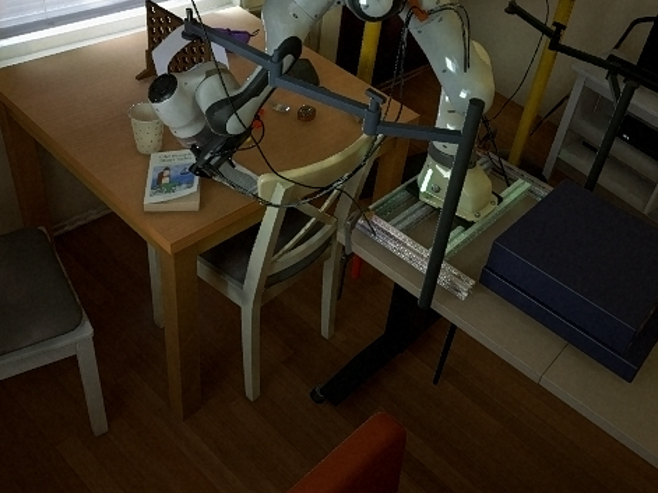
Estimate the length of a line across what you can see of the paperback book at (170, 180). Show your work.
True size ~ 13.5 cm
Edge pixels: (146, 180), (201, 180)
Size in the image = 201 - 146 = 55 px
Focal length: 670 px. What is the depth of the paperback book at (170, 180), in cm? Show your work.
Depth = focal length * true size / size in the image = 670 * 13.5 / 55 = 164.5 cm
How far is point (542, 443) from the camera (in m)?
2.11
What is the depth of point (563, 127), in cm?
305.0
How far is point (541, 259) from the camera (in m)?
1.50
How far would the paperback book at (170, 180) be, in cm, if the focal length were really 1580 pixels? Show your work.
Depth = focal length * true size / size in the image = 1580 * 13.5 / 55 = 387.8 cm
